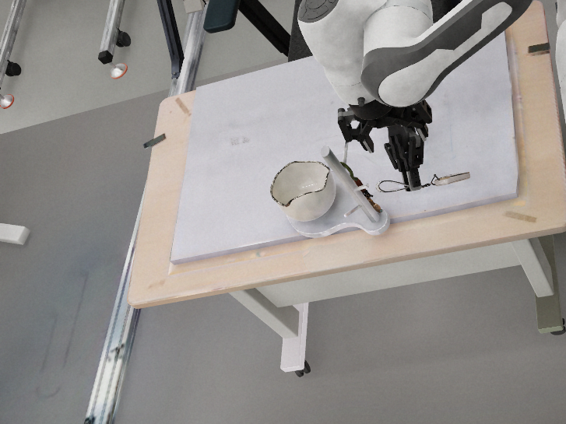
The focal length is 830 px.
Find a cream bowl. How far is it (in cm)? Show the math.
Position in the image: (298, 190)
Endpoints: (282, 211), (327, 166)
Apparent span = √((327 - 282)² + (211 - 166)²) = 64 px
Actual span ≈ 13.3 cm
Distance = focal length × actual span / apparent span = 830 × 13.3 / 64 = 172.5 cm
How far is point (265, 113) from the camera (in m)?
1.97
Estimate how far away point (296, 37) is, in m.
2.36
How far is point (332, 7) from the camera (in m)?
1.09
